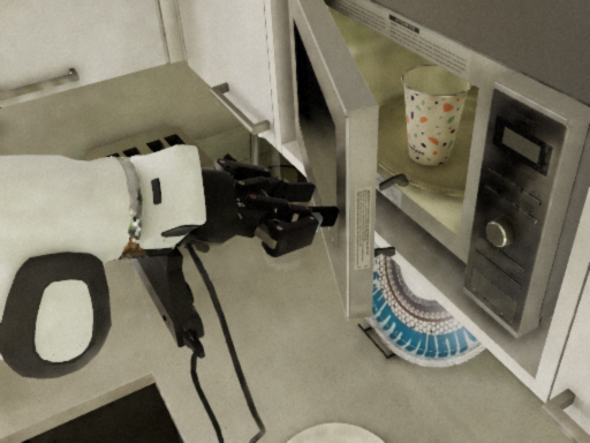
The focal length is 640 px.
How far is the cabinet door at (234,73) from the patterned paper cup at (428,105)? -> about 42.5 cm
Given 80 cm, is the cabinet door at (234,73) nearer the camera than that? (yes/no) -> no
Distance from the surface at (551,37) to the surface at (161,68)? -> about 123.2 cm
